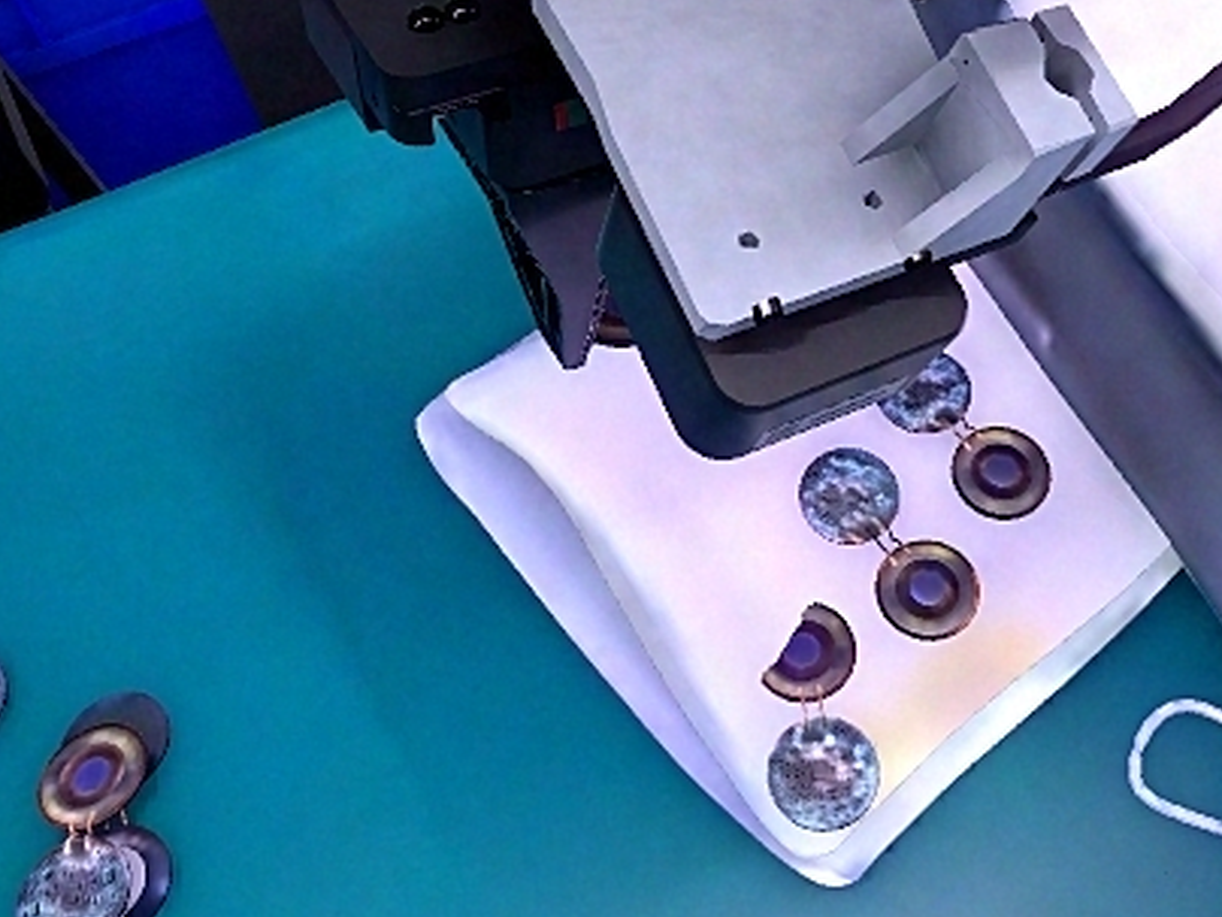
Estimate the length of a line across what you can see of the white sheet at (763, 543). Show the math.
Actual size ≈ 13.7 cm
Endpoints: (602, 674), (1019, 336)
Size in the image = √((1019 − 602)² + (674 − 336)²) = 537 px
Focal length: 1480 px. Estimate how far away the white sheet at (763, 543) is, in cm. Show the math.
Distance from the camera = focal length × actual size / size in the image = 1480 × 13.7 / 537 = 37.8 cm
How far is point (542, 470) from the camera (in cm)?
36.4
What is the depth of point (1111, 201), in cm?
33.5
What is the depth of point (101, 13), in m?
1.25
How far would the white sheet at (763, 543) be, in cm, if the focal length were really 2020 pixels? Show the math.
Distance from the camera = focal length × actual size / size in the image = 2020 × 13.7 / 537 = 51.5 cm
